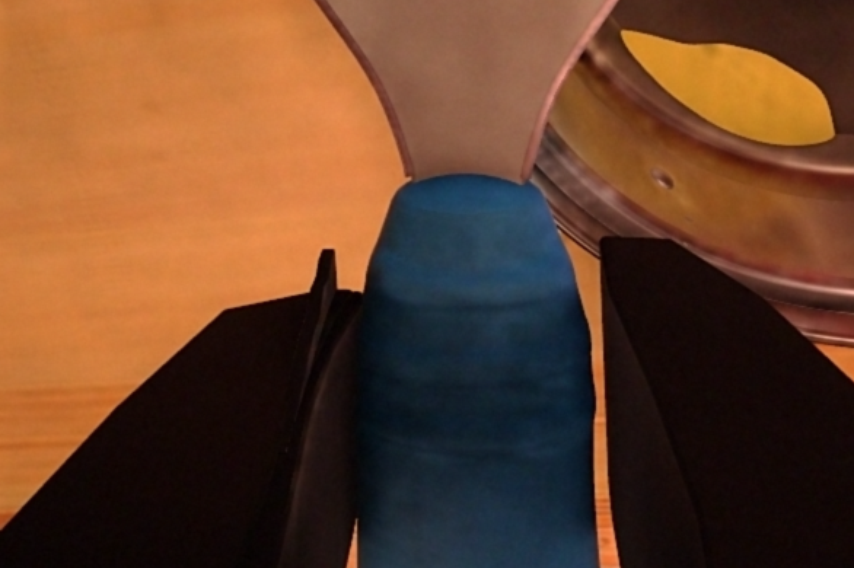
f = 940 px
For the fingers to point straight at the yellow rag at <767, 93>, how much horizontal and vertical travel is needed? right by 36 mm; up by 7 mm
How far does the camera sit from the yellow rag at <767, 93>? 117 mm
